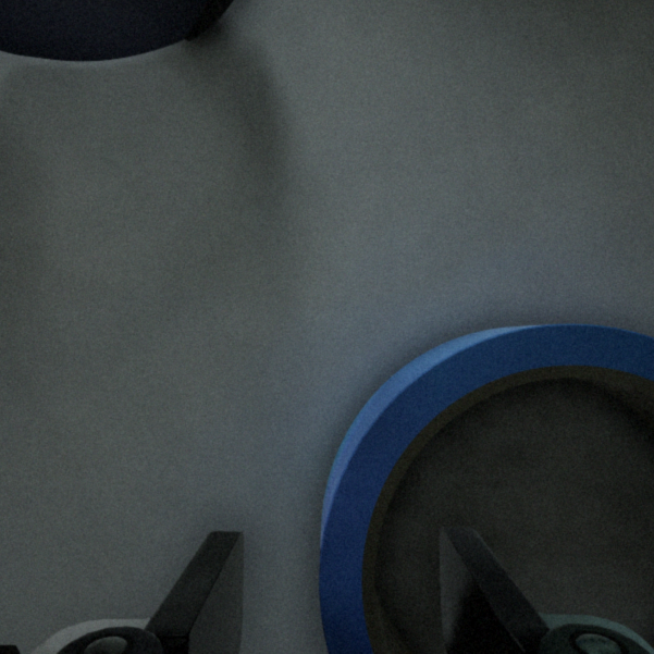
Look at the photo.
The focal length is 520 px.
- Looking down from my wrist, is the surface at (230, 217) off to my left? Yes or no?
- yes
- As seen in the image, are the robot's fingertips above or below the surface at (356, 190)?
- In the image, the robot's fingertips are below the surface at (356, 190).
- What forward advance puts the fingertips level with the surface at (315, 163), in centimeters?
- That'd be 2.2 cm.
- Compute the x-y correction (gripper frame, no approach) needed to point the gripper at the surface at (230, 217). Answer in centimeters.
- Move the gripper 2.7 cm to the left and 7.6 cm up.
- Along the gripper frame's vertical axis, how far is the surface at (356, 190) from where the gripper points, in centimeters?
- The up/down offset of the surface at (356, 190) from the tool axis, in the gripper's frame, is 8.2 cm up.
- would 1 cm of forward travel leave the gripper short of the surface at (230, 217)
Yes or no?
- yes
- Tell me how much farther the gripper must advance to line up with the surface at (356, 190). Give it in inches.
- Still 0.9 in.
